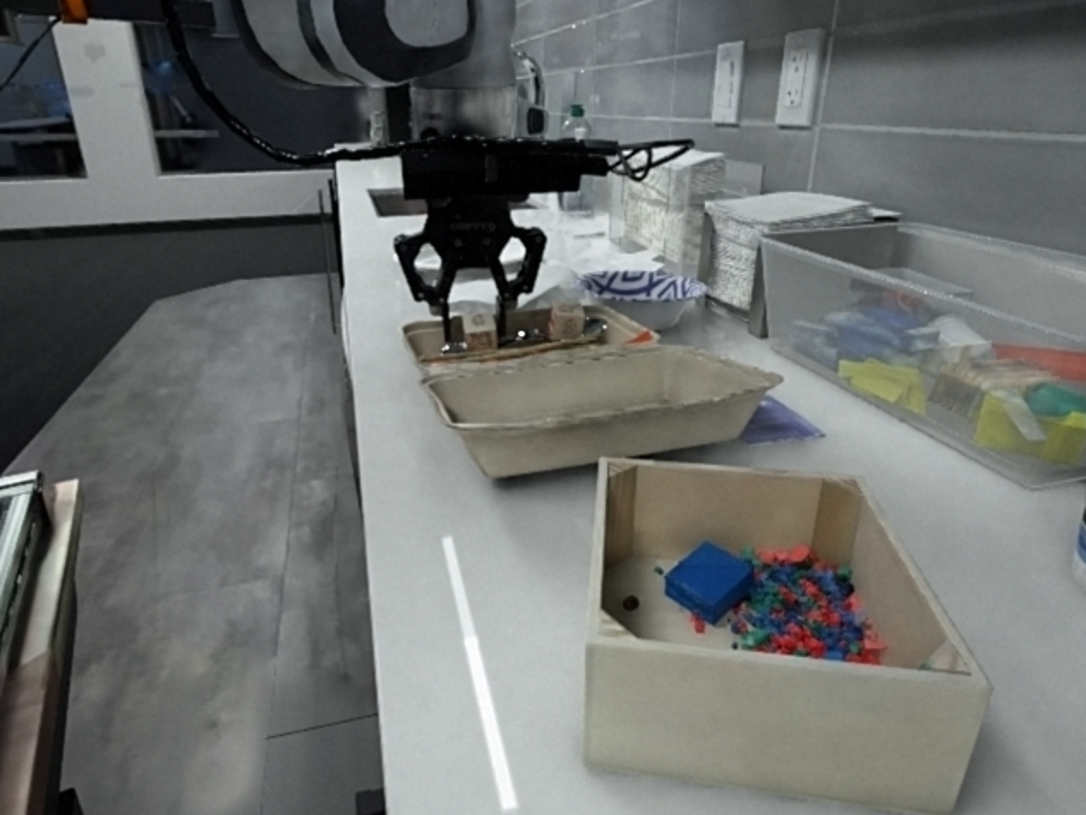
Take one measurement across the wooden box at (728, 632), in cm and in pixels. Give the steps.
Physical span ≈ 13.2 cm
Edge pixels: (587, 621), (972, 652)
Span in the image = sqrt((972 - 587)^2 + (652 - 621)^2) = 386 px
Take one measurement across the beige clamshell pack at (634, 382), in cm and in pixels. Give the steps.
Physical span ≈ 25.5 cm
Edge pixels: (430, 401), (770, 371)
Span in the image = sqrt((770 - 430)^2 + (401 - 371)^2) = 341 px
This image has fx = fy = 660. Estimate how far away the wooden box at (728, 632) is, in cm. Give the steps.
Depth = focal length * physical span / span in the image = 660 * 13.2 / 386 = 22.6 cm
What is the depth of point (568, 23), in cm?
165.6
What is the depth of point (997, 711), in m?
0.277
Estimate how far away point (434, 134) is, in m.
0.524
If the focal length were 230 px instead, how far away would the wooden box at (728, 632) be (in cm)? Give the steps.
Depth = focal length * physical span / span in the image = 230 * 13.2 / 386 = 7.9 cm
